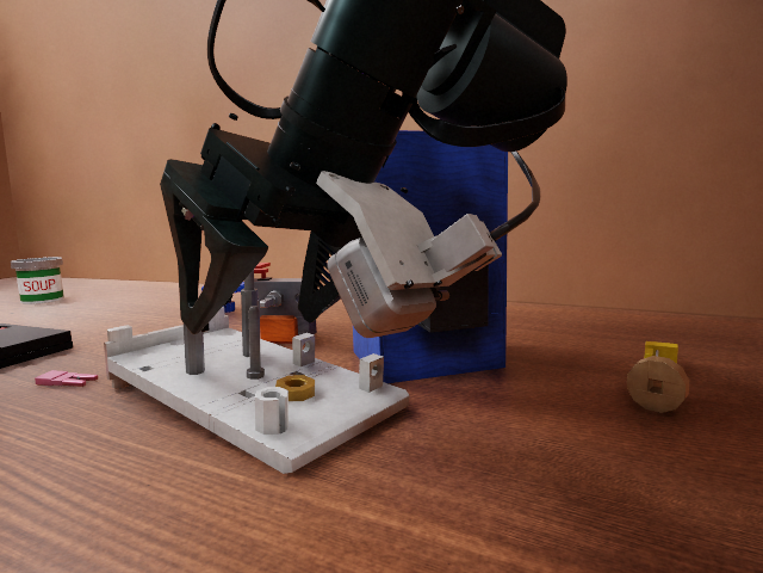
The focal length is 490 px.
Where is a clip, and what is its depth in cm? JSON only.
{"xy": [54, 380], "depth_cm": 42.7}
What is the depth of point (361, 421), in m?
0.317
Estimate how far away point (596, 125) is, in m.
0.628
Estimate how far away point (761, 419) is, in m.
0.324
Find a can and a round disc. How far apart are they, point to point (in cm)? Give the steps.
Can: at (32, 277), depth ≈ 82.3 cm
Round disc: at (641, 395), depth ≈ 34.4 cm
Offset in the image plane ≈ 76.8 cm
Depth offset = 82.3 - 34.4 = 47.9 cm
Total distance = √(offset in the image plane² + depth offset²) = √(76.8² + 47.9²) = 90.5 cm
